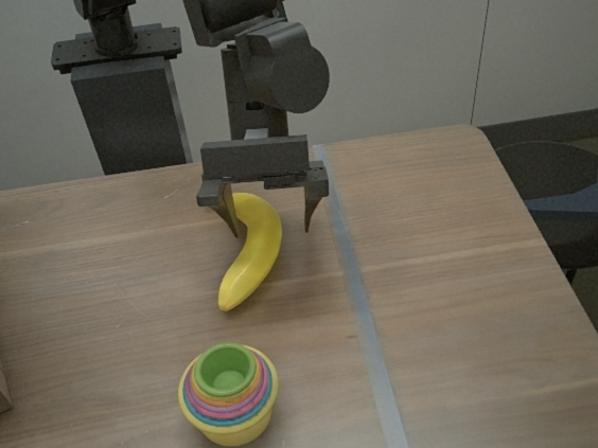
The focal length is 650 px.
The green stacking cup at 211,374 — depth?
0.553 m
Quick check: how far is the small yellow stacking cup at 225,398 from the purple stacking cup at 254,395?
0.025 m
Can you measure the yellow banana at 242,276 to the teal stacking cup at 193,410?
0.162 m
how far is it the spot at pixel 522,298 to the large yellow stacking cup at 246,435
0.312 m
